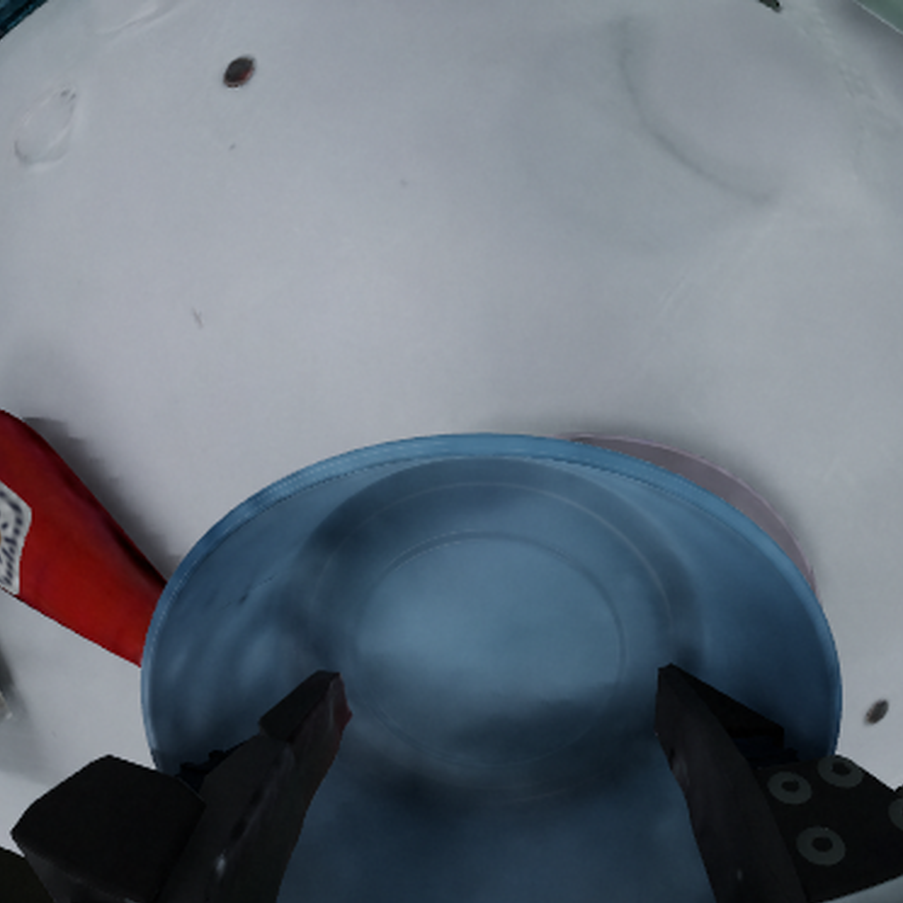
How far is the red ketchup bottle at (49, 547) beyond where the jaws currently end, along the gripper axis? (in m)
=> 0.067
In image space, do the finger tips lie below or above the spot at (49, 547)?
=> below
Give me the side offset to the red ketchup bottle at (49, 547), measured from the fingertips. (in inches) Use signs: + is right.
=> -8.0
